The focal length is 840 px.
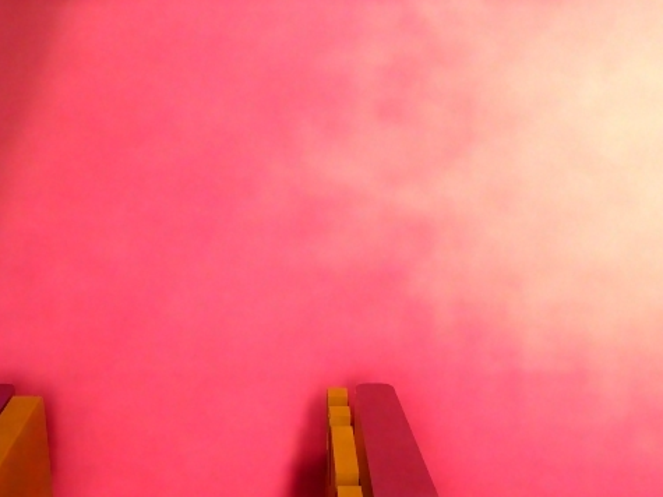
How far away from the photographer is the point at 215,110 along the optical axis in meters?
0.101

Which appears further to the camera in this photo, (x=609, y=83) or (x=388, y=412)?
(x=609, y=83)

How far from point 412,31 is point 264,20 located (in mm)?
18

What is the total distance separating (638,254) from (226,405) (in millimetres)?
51

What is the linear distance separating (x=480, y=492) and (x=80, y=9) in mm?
75

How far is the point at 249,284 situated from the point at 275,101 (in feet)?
0.074

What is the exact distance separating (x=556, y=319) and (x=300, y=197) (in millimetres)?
33

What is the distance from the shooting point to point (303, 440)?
9.5 centimetres

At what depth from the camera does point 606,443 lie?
97 millimetres

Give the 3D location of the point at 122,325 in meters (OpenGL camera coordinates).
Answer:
(-0.024, -0.009, -0.096)

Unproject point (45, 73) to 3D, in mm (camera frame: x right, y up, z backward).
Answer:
(-35, 21, -101)

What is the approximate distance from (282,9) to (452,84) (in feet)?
0.075

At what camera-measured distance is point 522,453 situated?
0.096 meters

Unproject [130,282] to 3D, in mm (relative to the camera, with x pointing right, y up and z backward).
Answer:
(-24, -4, -97)

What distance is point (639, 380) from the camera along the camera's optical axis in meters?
0.098

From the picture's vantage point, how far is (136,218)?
98 millimetres

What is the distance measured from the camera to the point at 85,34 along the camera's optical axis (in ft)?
0.333

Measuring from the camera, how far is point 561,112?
0.336 ft

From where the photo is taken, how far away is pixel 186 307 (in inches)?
3.82

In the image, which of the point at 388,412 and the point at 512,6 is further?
the point at 512,6
